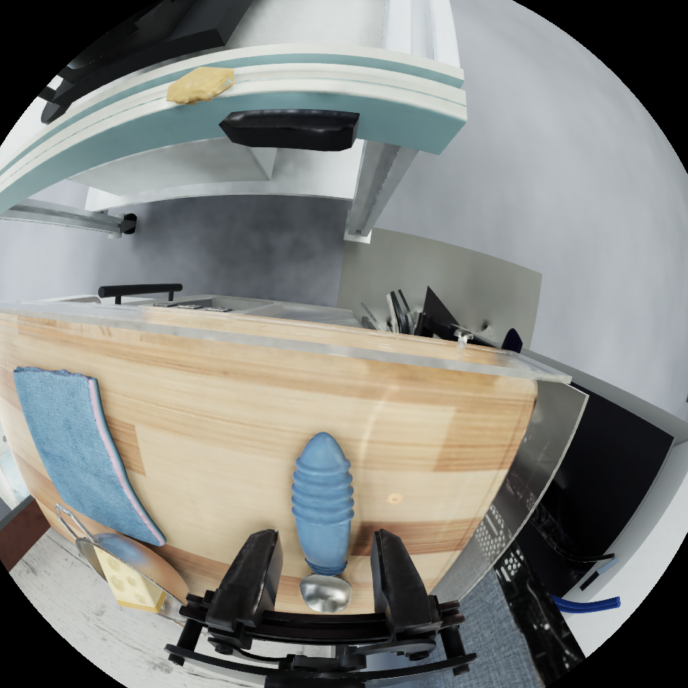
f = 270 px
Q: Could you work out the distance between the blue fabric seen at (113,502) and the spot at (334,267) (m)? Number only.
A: 0.555
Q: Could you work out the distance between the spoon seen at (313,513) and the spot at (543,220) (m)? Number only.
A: 0.834
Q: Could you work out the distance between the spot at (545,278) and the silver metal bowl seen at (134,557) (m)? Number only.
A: 0.887
